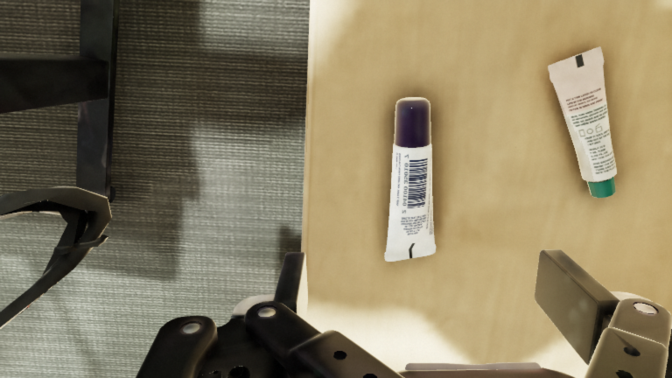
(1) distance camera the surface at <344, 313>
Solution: About 23.7 cm.
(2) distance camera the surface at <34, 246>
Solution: About 106.5 cm.
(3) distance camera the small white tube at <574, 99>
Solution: About 19.2 cm.
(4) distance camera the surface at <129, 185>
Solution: About 101.5 cm.
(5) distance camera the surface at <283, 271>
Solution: About 13.7 cm.
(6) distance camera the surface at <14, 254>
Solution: About 107.2 cm.
